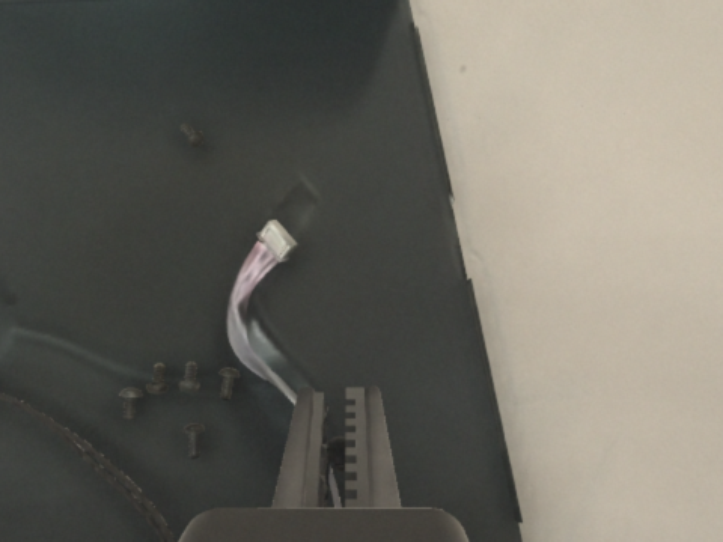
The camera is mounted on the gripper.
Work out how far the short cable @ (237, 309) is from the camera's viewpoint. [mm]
It's 175 mm away.

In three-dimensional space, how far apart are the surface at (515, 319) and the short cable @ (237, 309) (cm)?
About 9.5 cm.

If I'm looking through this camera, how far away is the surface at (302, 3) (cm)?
22.2 cm, roughly.

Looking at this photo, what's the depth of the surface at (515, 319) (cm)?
That's 19.0 cm.

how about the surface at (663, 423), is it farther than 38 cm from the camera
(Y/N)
N

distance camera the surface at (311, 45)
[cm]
21.5 cm.

